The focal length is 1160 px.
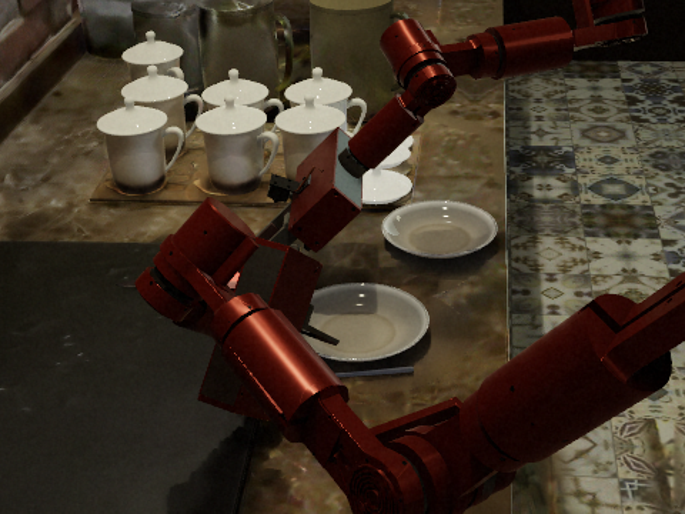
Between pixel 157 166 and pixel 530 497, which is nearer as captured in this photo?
pixel 157 166

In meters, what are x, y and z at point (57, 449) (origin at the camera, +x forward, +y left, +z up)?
(1.136, 0.279, -0.188)

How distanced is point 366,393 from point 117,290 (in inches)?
14.34

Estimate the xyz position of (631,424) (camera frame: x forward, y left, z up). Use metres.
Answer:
(2.426, -0.605, -0.351)

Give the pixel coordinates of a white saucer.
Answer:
(445, 234)

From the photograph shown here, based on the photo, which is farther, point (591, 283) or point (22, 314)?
point (591, 283)

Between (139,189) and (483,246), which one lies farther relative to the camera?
(139,189)

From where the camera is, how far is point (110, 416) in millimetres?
1180

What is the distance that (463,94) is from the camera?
6.314ft

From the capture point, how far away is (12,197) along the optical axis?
64.66 inches

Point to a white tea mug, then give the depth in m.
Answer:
(236, 157), 1.577 m

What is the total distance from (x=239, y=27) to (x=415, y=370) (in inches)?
29.44

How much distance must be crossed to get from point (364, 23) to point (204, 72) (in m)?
0.27

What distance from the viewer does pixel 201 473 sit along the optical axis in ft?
3.60

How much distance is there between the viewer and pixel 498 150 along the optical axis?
1.73 m

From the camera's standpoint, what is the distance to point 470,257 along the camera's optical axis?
145.0 cm

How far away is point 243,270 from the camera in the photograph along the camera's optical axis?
109.7cm

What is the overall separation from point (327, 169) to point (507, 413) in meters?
0.61

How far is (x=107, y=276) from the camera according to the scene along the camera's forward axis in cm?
142.7
